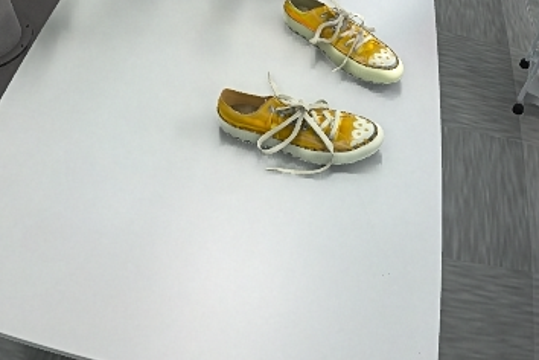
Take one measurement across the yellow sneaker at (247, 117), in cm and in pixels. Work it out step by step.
Actual span ≈ 9.6 cm
Endpoints: (218, 112), (282, 123)
Span in the image = √((282 − 218)² + (123 − 112)²) = 65 px
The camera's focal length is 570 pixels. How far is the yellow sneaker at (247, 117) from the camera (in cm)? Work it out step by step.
Depth = focal length × actual span / span in the image = 570 × 9.6 / 65 = 84.2 cm
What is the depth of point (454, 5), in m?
2.282
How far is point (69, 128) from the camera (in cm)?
85.0
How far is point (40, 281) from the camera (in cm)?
70.0
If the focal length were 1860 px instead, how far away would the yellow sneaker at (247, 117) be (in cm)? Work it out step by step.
Depth = focal length × actual span / span in the image = 1860 × 9.6 / 65 = 274.7 cm
